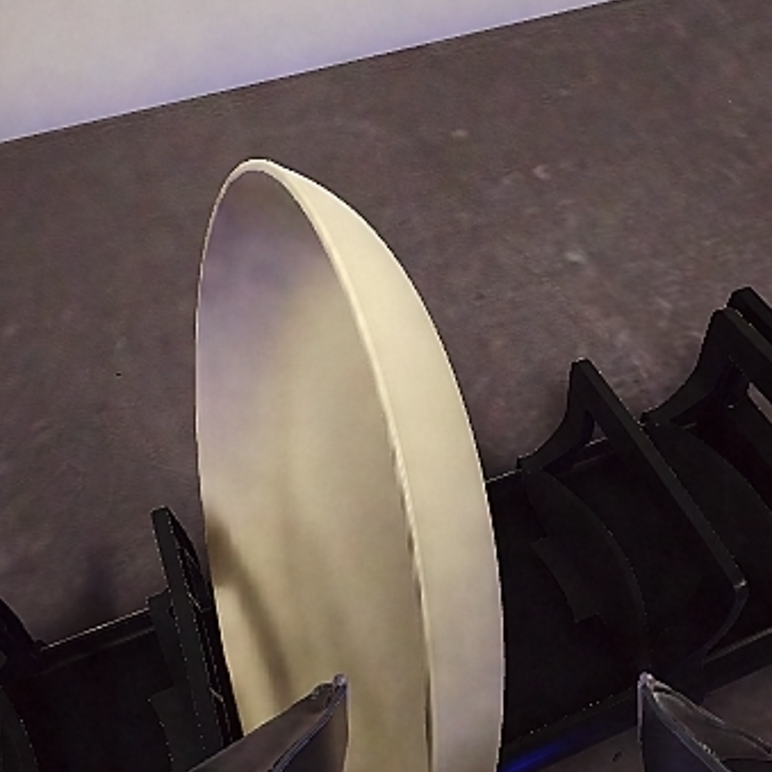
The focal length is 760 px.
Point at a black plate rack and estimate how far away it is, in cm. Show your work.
Pixel: (656, 581)
Edge pixels: (616, 394), (741, 678)
Span in the image = sqrt((741 - 616)**2 + (678 - 394)**2) = 310 px
True span ~ 11.0 cm
Distance = focal length * true span / span in the image = 760 * 11.0 / 310 = 27.0 cm
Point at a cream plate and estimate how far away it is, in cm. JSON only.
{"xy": [306, 520], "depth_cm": 25.3}
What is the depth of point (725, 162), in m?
0.462
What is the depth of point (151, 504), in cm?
33.7
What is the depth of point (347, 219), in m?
0.143
